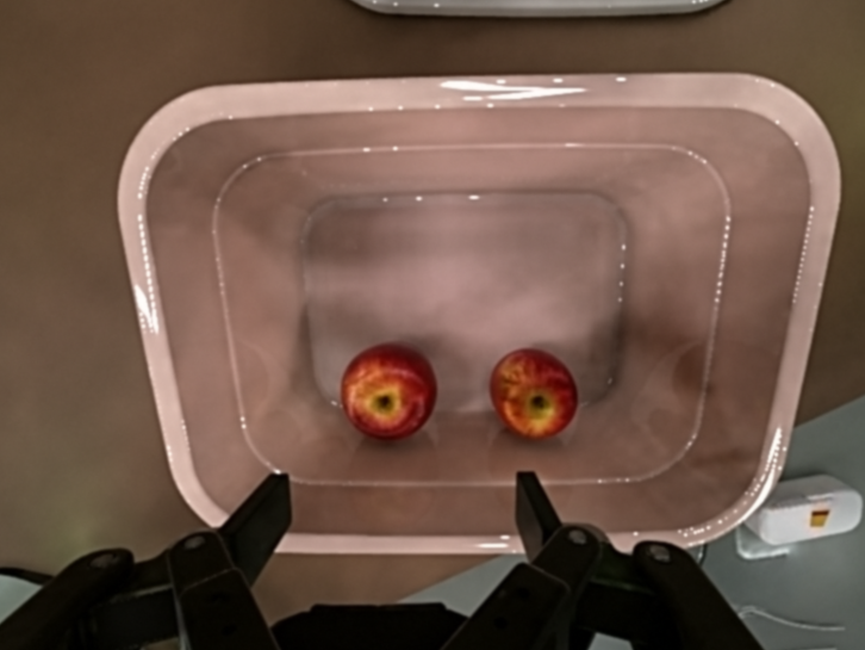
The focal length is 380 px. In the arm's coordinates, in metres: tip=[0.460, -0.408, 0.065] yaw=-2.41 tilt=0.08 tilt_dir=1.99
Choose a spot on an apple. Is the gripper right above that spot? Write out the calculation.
Apple: at (379, 401)
Spot straight below the gripper: (424, 383)
Offset right in the image ≈ -0.034 m
Offset up in the image ≈ -0.014 m
Image right, in the arm's axes = (cos(yaw), sin(yaw)) = (cos(-2.41), sin(-2.41)) = (-0.744, -0.668)
Image up, in the arm's axes = (-sin(yaw), cos(yaw)) = (0.668, -0.744)
Move = offset right · image right + offset up · image up = -0.034 · (-0.744, -0.668) + (-0.014) · (0.668, -0.744) = (0.016, 0.033) m
Target = tip + move = (0.460, -0.408) + (0.016, 0.033) = (0.476, -0.375) m
Distance to move = √(0.016² + 0.033²) = 0.037 m
Lined up (within 0.02 m)? 0.037 ≥ 0.02, so no
